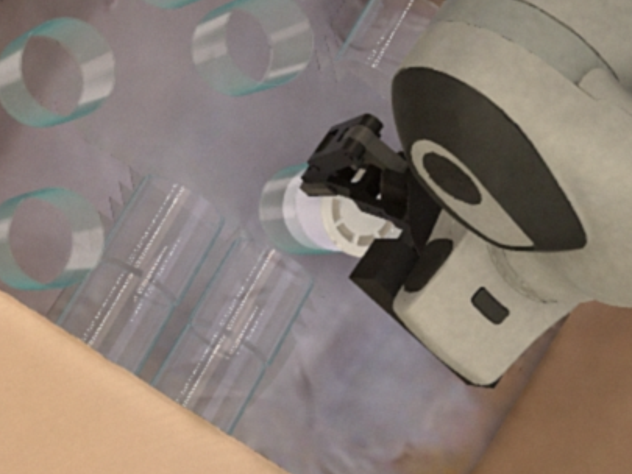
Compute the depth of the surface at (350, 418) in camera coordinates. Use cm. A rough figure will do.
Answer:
124 centimeters.
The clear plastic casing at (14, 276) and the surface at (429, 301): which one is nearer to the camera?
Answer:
The surface at (429, 301).
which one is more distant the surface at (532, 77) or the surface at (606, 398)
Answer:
The surface at (606, 398).
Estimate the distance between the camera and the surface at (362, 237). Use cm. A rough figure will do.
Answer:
116 centimeters.
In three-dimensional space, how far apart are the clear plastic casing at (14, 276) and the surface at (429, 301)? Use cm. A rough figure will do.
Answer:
27 centimeters.
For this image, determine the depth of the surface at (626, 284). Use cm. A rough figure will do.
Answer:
89 centimeters.
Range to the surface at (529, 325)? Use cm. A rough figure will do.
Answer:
98 centimeters.
